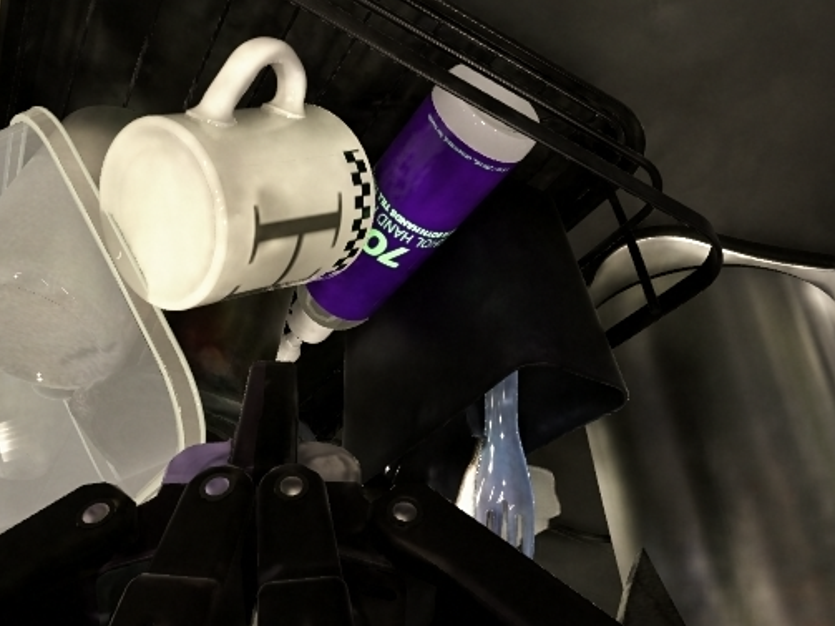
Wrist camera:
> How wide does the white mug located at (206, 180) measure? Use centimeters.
Looks like 10.5 centimeters.
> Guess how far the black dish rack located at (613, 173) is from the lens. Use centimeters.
About 22.3 centimeters.
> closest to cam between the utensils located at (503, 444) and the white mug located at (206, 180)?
The white mug is the nearer one.
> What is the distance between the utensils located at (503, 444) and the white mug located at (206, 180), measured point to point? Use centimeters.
Roughly 18.3 centimeters.
